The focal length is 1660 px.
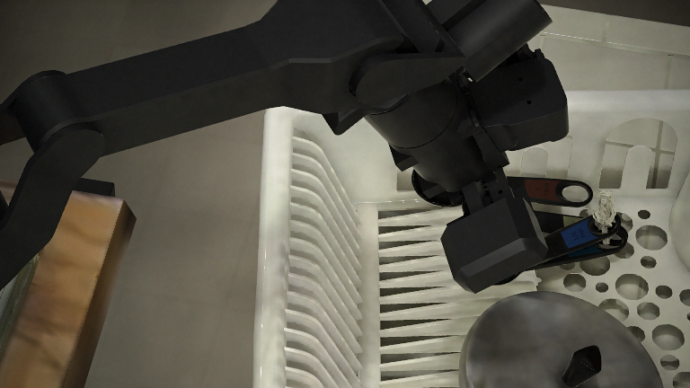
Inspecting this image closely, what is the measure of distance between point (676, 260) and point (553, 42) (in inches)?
9.95

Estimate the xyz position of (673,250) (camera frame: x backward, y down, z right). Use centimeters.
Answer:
(-128.4, 4.3, 25.4)

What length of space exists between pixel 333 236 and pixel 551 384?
195 mm

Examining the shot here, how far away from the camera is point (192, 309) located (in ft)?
7.759

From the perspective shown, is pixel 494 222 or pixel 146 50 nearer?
pixel 494 222

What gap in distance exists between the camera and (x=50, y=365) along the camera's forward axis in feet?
4.203

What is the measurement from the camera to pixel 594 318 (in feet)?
3.938

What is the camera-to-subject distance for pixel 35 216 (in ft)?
2.976

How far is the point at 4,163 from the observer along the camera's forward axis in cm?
252.9

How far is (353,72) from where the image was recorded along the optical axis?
0.962m

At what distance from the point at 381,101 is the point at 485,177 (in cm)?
14.8

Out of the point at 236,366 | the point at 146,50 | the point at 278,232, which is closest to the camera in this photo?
the point at 278,232

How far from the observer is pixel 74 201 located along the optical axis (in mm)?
1376

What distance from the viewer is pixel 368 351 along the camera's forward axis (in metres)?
1.224

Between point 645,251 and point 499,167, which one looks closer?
point 499,167

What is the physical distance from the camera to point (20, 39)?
8.815 feet

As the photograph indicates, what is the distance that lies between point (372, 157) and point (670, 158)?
0.259 meters

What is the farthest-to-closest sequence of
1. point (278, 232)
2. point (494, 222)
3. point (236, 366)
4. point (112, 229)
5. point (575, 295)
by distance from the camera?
point (236, 366) > point (112, 229) > point (575, 295) > point (278, 232) > point (494, 222)

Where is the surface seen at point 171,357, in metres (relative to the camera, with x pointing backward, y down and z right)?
(-2.315, 0.229, -0.243)

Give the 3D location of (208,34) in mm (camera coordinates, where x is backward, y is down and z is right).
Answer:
(-2692, -259, -221)

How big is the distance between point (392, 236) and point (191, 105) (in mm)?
386

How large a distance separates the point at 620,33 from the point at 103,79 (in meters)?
0.647

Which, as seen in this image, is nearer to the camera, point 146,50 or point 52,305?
point 52,305
